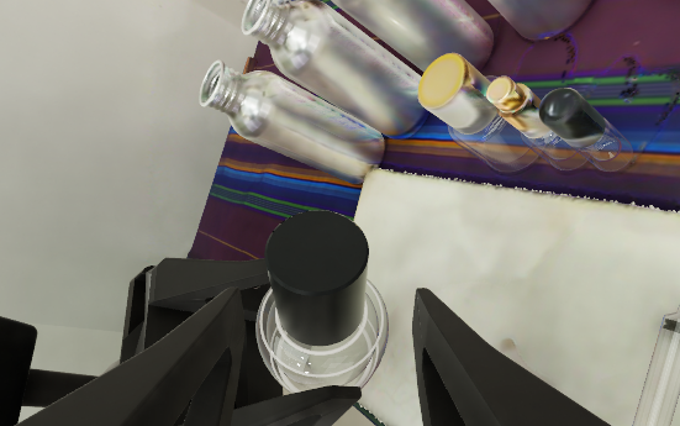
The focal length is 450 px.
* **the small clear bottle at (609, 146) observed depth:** 0.22 meters
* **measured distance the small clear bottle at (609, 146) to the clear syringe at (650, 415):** 0.12 meters
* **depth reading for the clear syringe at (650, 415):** 0.19 meters
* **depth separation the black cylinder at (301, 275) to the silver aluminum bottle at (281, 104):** 0.22 meters
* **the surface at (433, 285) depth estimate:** 0.30 meters
